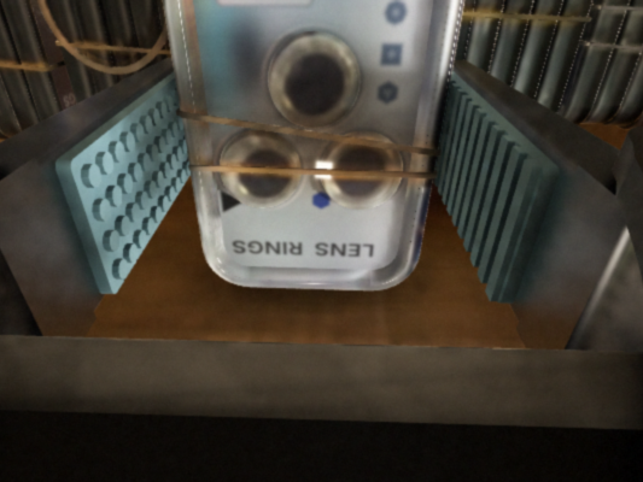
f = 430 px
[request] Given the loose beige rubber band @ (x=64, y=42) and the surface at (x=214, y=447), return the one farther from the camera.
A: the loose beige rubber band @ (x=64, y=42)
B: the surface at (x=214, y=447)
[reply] A
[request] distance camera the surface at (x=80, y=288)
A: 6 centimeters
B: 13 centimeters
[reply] A
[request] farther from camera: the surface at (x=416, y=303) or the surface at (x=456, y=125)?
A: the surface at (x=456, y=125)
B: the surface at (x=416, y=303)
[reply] B
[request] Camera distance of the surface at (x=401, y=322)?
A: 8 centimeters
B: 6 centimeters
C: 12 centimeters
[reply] C
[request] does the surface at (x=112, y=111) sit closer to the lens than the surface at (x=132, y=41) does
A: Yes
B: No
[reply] A
